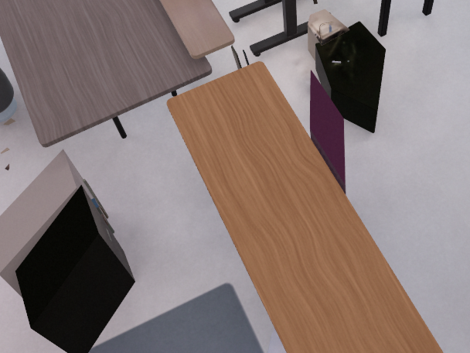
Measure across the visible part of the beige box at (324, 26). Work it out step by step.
Physical size ~ 19.5 cm
Edges: (307, 42), (335, 17)
Size in the image = sqrt((335 - 307)**2 + (42 - 17)**2) = 38 px
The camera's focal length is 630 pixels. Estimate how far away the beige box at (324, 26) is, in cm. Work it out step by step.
Depth = focal length * physical size / size in the image = 630 * 19.5 / 38 = 323.3 cm
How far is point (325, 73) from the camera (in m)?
3.000
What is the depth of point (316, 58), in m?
3.157
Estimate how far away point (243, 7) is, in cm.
344.7
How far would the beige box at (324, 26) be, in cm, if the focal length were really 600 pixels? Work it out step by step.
Depth = focal length * physical size / size in the image = 600 * 19.5 / 38 = 307.9 cm
